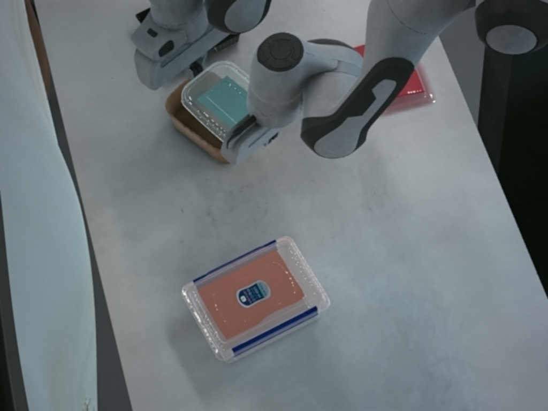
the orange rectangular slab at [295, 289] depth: 2.39 m
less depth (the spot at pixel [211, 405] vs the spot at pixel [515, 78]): the spot at pixel [211, 405]
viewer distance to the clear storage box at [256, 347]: 2.41 m
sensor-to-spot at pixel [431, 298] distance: 2.45 m
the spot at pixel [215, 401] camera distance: 2.39 m
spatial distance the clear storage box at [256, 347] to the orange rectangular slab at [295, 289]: 0.12 m
